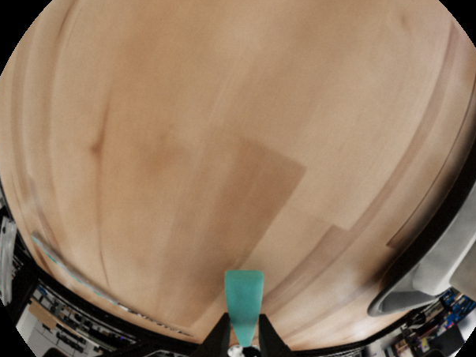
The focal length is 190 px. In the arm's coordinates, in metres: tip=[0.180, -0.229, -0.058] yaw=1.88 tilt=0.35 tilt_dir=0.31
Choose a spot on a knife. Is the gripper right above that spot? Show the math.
Knife: pixel (113, 301)
Where the gripper would land: (244, 297)
Offset right in the picture ≈ -0.141 m
Offset up in the picture ≈ -0.042 m
Picture right, in the arm's axes = (cos(yaw), sin(yaw)) = (cos(1.88), sin(1.88)) = (-0.304, 0.953)
Picture up, in the arm's axes = (-sin(yaw), cos(yaw)) = (-0.953, -0.304)
Move = offset right × picture right + offset up × picture up = -0.141 × (-0.304, 0.953) + (-0.042) × (-0.953, -0.304) = (0.083, -0.122) m
New position = tip + move = (0.180, -0.229) + (0.083, -0.122) = (0.263, -0.351) m
Length of the move = √(0.083² + (-0.122)²) = 0.148 m
Lined up (within 0.02 m)? 0.148 ≥ 0.02, so no
